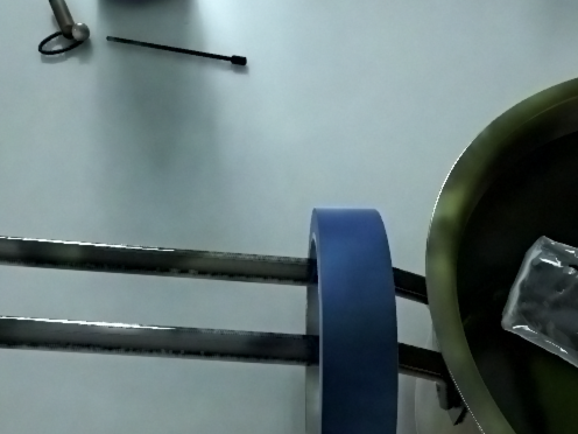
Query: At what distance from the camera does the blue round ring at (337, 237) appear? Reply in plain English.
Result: Close to 15.9 centimetres.
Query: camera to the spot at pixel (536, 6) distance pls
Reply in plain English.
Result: I'd say 40.3 centimetres.
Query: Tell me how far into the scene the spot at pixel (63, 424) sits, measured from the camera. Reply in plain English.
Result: 24.2 centimetres or so.
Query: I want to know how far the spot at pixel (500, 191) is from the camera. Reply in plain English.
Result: About 20.7 centimetres from the camera.
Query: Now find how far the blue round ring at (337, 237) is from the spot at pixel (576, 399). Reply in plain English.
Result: roughly 14.7 centimetres
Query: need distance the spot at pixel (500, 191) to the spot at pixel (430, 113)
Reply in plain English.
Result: ~14.8 centimetres
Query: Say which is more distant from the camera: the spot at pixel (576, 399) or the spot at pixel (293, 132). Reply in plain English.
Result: The spot at pixel (293, 132) is farther.
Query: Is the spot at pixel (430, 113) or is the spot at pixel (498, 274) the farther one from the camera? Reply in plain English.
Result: The spot at pixel (430, 113) sits farther back.
